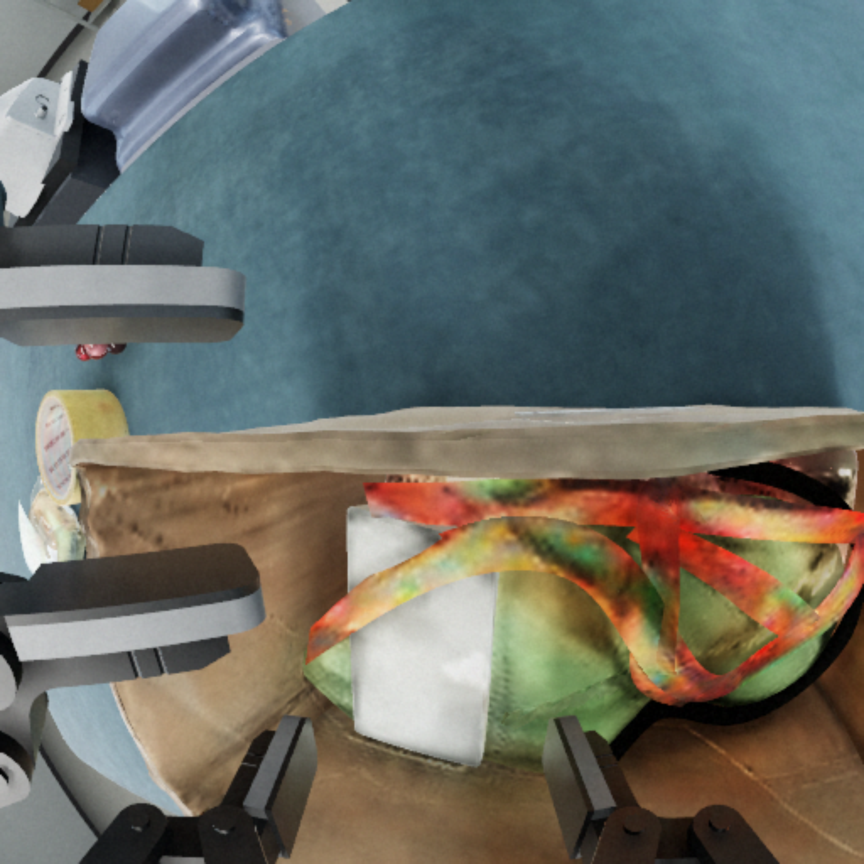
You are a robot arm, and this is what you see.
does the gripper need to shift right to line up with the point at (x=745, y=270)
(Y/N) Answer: Y.
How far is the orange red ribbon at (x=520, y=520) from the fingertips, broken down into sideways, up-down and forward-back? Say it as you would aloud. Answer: Right: twenty-five millimetres, up: sixty-two millimetres and forward: twenty millimetres.
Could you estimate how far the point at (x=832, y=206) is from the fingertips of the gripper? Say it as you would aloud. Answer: Two hundred eighty-four millimetres.
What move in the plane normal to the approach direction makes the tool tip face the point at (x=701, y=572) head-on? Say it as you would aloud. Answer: Right: eighty-three millimetres and up: forty-three millimetres.
